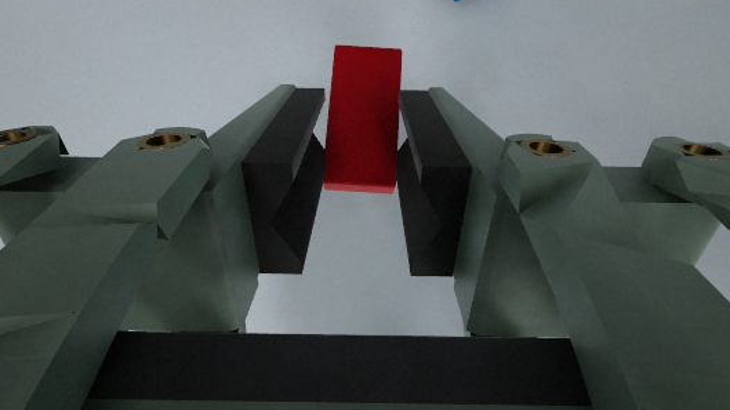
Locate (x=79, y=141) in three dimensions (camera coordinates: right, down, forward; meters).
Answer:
(-0.176, -0.039, 0.228)

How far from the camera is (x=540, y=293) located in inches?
2.01

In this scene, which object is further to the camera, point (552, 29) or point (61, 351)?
point (552, 29)

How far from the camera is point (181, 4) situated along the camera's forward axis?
0.222m

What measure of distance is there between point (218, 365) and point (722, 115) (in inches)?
6.66

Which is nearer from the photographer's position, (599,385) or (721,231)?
(599,385)

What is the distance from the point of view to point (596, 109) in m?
0.137

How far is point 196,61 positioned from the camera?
209 mm

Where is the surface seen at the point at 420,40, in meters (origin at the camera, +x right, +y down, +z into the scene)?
(0.025, -0.073, 0.167)

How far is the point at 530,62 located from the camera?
149 mm

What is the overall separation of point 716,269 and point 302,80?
0.581 feet

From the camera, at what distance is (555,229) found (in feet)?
0.098

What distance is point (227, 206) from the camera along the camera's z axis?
0.049 metres

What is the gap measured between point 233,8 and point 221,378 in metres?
0.229

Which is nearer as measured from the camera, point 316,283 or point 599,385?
point 599,385

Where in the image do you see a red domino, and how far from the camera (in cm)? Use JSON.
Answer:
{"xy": [371, 77], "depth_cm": 11.0}

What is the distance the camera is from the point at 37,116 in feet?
0.809

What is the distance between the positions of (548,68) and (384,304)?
0.114m
